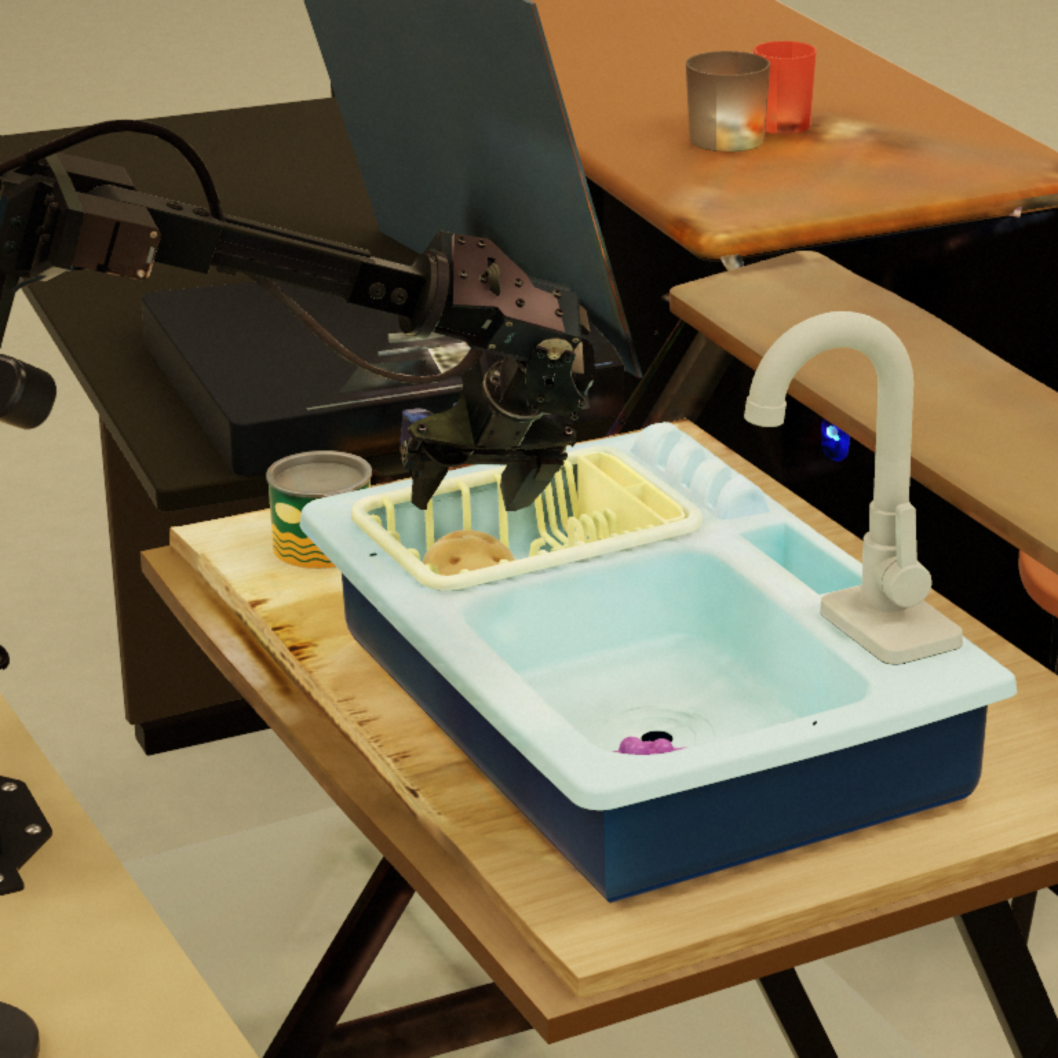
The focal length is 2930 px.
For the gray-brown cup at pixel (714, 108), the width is 0.07 m.
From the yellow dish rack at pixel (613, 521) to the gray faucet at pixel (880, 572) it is 0.22 m.
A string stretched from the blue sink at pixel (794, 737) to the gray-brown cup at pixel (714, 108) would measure 1.29 m.
